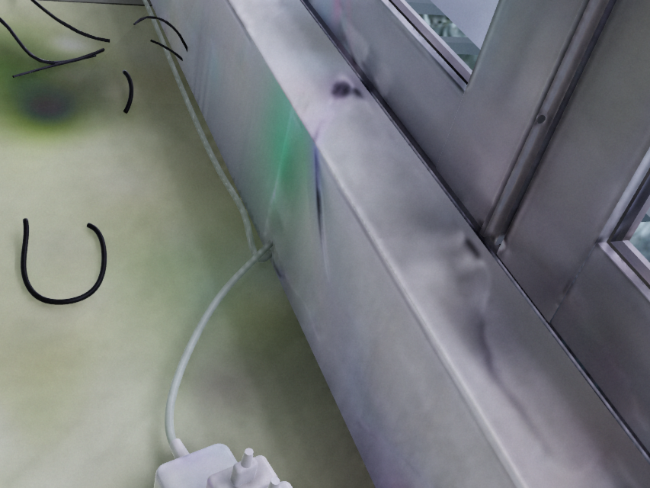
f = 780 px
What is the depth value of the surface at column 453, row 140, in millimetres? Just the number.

564

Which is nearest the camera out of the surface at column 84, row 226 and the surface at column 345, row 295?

surface at column 345, row 295

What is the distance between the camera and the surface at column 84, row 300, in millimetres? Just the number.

607

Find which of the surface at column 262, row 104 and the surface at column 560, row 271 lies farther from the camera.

surface at column 262, row 104

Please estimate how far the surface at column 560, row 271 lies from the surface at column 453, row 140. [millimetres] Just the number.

140

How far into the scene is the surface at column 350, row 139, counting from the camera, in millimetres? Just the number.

603

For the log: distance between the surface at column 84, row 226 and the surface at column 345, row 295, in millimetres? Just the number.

259

